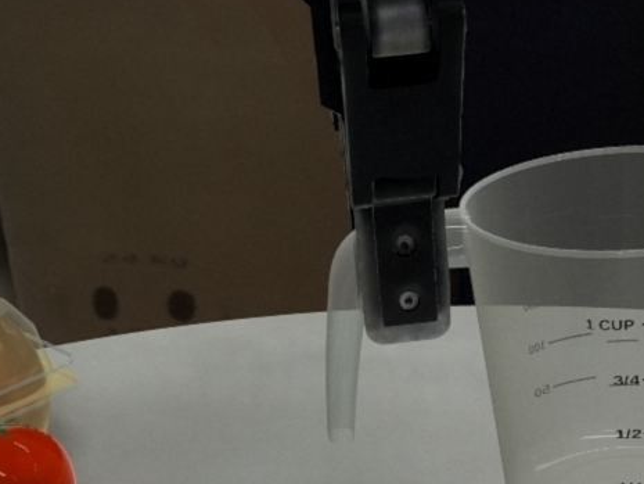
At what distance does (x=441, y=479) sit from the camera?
0.543 metres

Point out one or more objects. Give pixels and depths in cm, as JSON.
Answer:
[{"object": "clear plastic measuring jug", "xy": [583, 248], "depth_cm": 42.1}]

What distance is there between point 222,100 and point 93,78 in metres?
0.101

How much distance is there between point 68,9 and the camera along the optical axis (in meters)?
1.049

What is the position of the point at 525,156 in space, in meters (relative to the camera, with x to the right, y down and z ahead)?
(0.134, -0.057, 0.987)

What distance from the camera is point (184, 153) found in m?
1.065

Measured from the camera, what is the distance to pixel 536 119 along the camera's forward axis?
38.41 inches

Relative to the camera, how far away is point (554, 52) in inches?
37.62

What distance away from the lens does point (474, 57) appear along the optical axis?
97.3cm

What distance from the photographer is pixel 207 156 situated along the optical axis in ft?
3.479

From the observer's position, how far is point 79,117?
3.545 ft

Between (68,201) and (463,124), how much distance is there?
1.036ft

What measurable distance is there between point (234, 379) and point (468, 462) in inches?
5.23

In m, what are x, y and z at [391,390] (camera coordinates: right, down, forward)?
(0.029, 0.063, 0.618)
